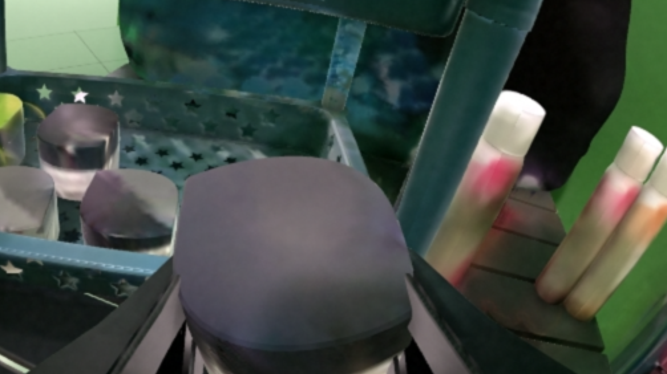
**Please say distance from gripper finger tip until the slim cosmetic bottle near column 621, row 252. Measure in inches.**
11.6 inches

